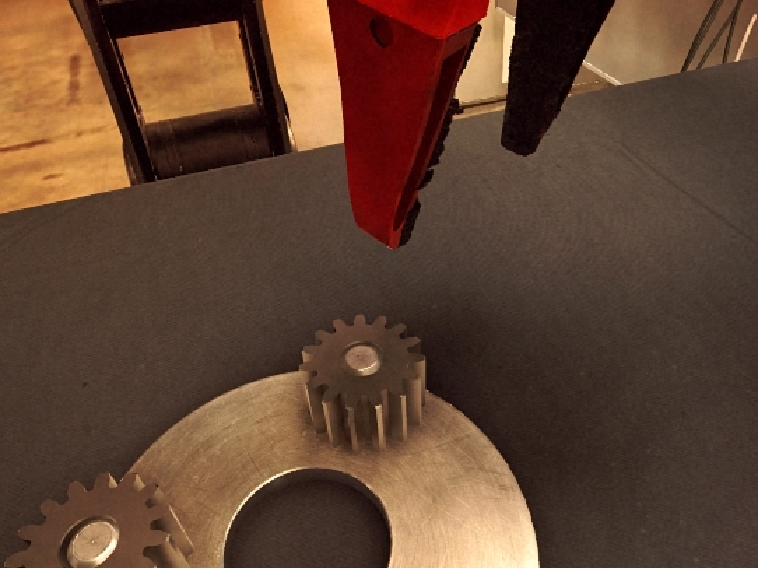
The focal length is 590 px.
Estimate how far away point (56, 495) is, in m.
0.204
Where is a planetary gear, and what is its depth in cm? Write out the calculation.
Position in the image: (329, 388)
Edges: (361, 315), (361, 451)
Size in the image = 451 − 315 = 136 px
Physical size ≈ 4.7 cm
Distance = focal length × physical size ÷ size in the image = 590 × 4.7 ÷ 136 = 20.4 cm
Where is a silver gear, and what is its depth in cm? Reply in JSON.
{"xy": [157, 535], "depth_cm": 15.7}
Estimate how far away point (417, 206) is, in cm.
14.3
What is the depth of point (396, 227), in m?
0.147
